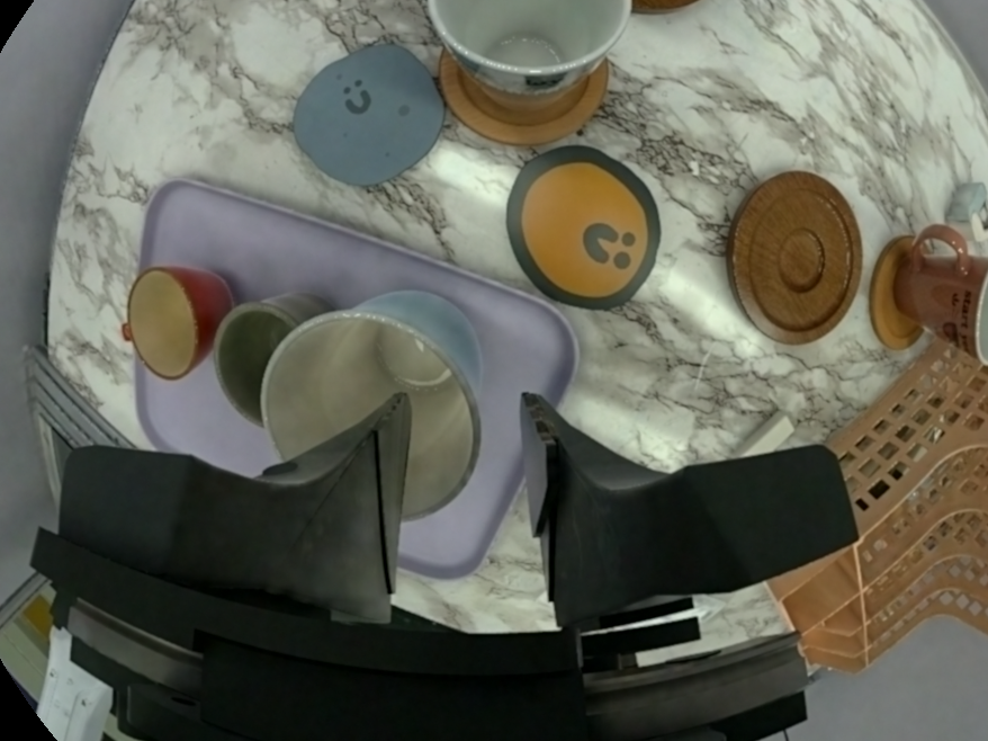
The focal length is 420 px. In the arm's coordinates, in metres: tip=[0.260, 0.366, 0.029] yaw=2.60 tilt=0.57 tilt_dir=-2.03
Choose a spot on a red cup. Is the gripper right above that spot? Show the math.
Red cup: at (165, 320)
Spot straight below the gripper: (472, 385)
Error right in the picture ~ -0.209 m
Error up in the picture ~ 0.011 m
Picture right, in the arm's axes = (cos(yaw), sin(yaw)) = (cos(2.60), sin(2.60)) = (-0.857, 0.516)
Picture up, in the arm's axes = (-sin(yaw), cos(yaw)) = (-0.516, -0.857)
Move = error right * picture right + error up * picture up = -0.209 * (-0.857, 0.516) + 0.011 * (-0.516, -0.857) = (0.173, -0.117) m
Target = tip + move = (0.260, 0.366) + (0.173, -0.117) = (0.433, 0.249) m
Length of the move = sqrt(0.173**2 + (-0.117)**2) = 0.209 m
Lined up (within 0.02 m)? 0.209 >= 0.02, so no
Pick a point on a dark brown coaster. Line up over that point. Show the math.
Dark brown coaster: at (799, 228)
Spot straight below the gripper: (472, 385)
Error right in the picture ~ 0.187 m
Error up in the picture ~ 0.067 m
Picture right, in the arm's axes = (cos(yaw), sin(yaw)) = (cos(2.60), sin(2.60)) = (-0.857, 0.516)
Picture up, in the arm's axes = (-sin(yaw), cos(yaw)) = (-0.516, -0.857)
Move = error right * picture right + error up * picture up = 0.187 * (-0.857, 0.516) + 0.067 * (-0.516, -0.857) = (-0.195, 0.039) m
Target = tip + move = (0.260, 0.366) + (-0.195, 0.039) = (0.065, 0.405) m
Length of the move = sqrt((-0.195)**2 + 0.039**2) = 0.199 m
Lined up to begin with (within 0.02 m)? 0.199 >= 0.02, so no
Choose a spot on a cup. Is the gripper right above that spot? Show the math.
Cup: at (504, 3)
Spot straight below the gripper: (472, 385)
Error right in the picture ~ 0.007 m
Error up in the picture ~ 0.162 m
Picture right, in the arm's axes = (cos(yaw), sin(yaw)) = (cos(2.60), sin(2.60)) = (-0.857, 0.516)
Picture up, in the arm's axes = (-sin(yaw), cos(yaw)) = (-0.516, -0.857)
Move = error right * picture right + error up * picture up = 0.007 * (-0.857, 0.516) + 0.162 * (-0.516, -0.857) = (-0.090, -0.135) m
Target = tip + move = (0.260, 0.366) + (-0.090, -0.135) = (0.170, 0.231) m
Length of the move = sqrt((-0.090)**2 + (-0.135)**2) = 0.162 m
Lined up (within 0.02 m)? 0.162 >= 0.02, so no
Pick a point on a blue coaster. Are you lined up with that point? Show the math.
Blue coaster: at (338, 124)
Spot straight below the gripper: (472, 385)
Error right in the picture ~ -0.087 m
Error up in the picture ~ 0.116 m
Picture right, in the arm's axes = (cos(yaw), sin(yaw)) = (cos(2.60), sin(2.60)) = (-0.857, 0.516)
Picture up, in the arm's axes = (-sin(yaw), cos(yaw)) = (-0.516, -0.857)
Move = error right * picture right + error up * picture up = -0.087 * (-0.857, 0.516) + 0.116 * (-0.516, -0.857) = (0.015, -0.144) m
Target = tip + move = (0.260, 0.366) + (0.015, -0.144) = (0.275, 0.222) m
Length of the move = sqrt(0.015**2 + (-0.144)**2) = 0.145 m
Lined up (within 0.02 m)? 0.145 >= 0.02, so no
